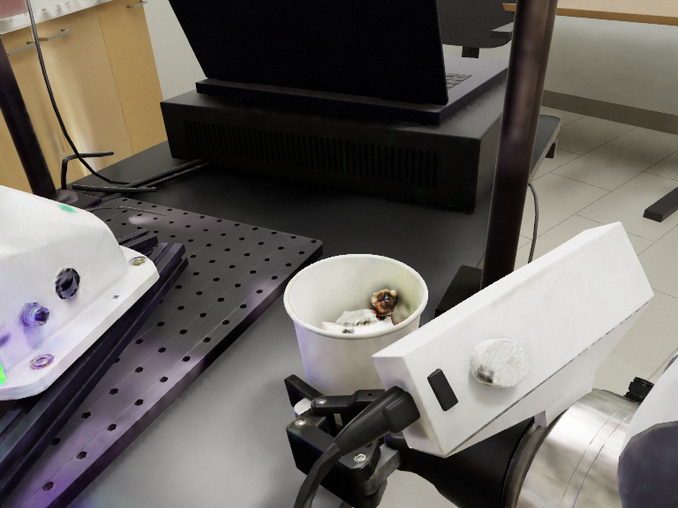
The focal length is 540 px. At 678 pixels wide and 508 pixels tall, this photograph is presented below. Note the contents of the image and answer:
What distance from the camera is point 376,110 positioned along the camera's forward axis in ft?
2.169

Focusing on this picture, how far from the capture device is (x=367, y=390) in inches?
11.87

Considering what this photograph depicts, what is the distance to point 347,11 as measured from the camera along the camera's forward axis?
60.5 cm

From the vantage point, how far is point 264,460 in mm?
356

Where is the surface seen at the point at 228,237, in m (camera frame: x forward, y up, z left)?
(0.596, 0.018, 0.122)

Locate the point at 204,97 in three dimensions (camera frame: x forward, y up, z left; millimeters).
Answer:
(810, 235, 202)

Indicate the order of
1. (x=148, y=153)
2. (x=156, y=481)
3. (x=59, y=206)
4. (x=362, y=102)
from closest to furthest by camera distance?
(x=156, y=481)
(x=59, y=206)
(x=362, y=102)
(x=148, y=153)

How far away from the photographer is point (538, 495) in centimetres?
20.3

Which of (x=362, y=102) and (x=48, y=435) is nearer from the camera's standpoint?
(x=48, y=435)

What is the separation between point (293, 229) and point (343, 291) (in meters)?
0.265

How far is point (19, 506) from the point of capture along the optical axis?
322mm

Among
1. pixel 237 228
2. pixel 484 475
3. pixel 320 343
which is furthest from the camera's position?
pixel 237 228

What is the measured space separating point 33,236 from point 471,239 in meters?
0.418

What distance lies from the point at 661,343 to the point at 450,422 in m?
1.615

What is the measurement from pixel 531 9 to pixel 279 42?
41.8 centimetres

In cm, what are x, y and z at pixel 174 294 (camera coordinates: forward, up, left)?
(50.7, -3.8, 15.5)

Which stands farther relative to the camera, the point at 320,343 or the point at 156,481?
the point at 156,481

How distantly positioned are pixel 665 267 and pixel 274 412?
185.4 centimetres

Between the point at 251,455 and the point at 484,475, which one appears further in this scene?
the point at 251,455

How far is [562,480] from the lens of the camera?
0.199 meters

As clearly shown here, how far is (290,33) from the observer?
0.674 m

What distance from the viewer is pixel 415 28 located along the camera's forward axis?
57.8 cm

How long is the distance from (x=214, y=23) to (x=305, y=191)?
10.24 inches
